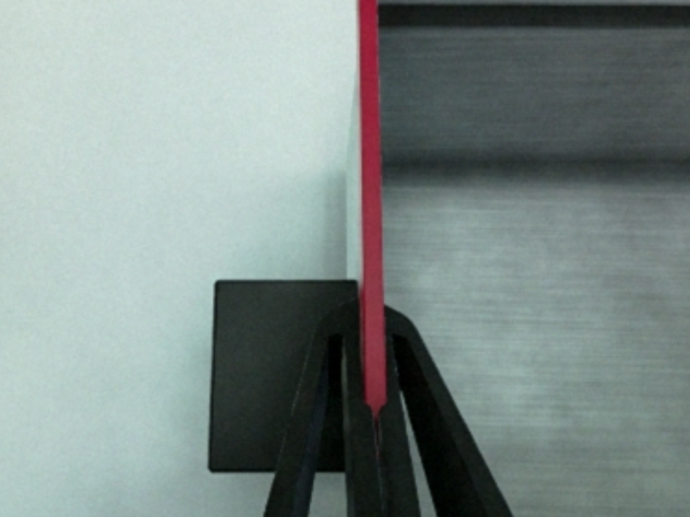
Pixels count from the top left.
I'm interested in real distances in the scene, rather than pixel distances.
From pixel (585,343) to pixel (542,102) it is 61 millimetres.
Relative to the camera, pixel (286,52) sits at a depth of 194 millimetres.
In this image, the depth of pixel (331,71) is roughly 193 millimetres.
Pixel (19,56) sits 193 millimetres from the camera.
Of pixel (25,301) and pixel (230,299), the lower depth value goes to pixel (230,299).
